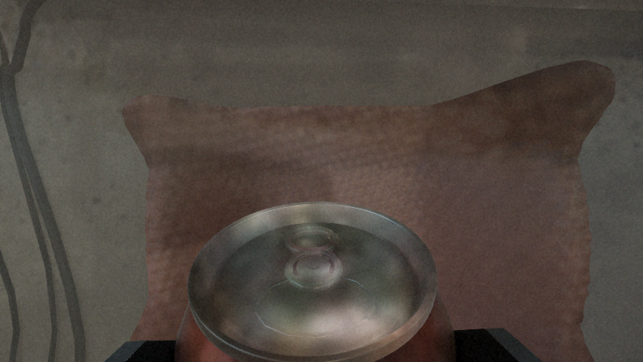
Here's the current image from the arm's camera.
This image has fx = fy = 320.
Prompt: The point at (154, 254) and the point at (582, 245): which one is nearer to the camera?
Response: point at (582, 245)

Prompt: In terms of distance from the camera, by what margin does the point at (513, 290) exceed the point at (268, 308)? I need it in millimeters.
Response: 216

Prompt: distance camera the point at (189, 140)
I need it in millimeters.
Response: 332

